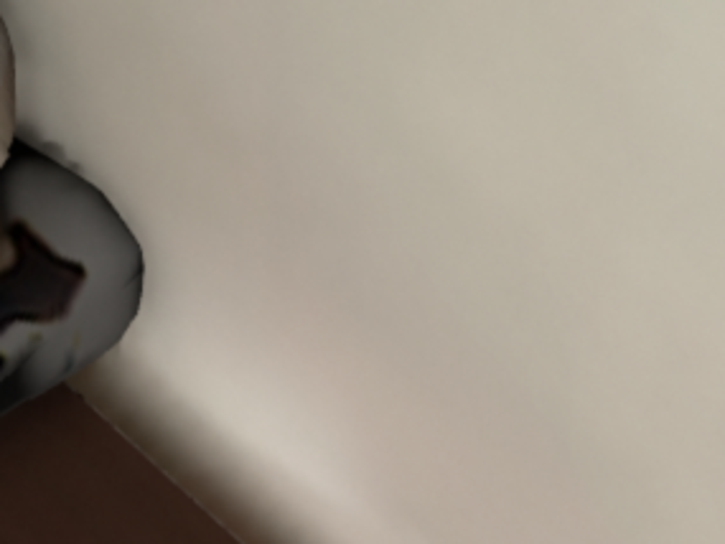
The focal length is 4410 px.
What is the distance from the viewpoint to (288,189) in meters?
1.30

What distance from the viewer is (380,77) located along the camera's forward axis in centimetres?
122.0

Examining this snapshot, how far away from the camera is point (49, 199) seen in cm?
140.0

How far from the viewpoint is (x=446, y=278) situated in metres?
1.25

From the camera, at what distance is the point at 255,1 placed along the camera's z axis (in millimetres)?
1254

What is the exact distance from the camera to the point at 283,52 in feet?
4.13

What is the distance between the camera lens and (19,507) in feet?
4.63

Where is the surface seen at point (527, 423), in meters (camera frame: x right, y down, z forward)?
(0.047, 0.043, 1.263)

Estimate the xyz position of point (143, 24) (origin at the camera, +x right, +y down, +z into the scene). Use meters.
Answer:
(-0.065, -0.074, 1.319)

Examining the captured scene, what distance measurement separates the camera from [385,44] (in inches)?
47.55

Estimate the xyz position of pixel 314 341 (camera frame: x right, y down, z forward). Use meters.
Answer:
(-0.015, 0.021, 1.346)

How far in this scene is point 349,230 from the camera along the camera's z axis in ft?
4.22
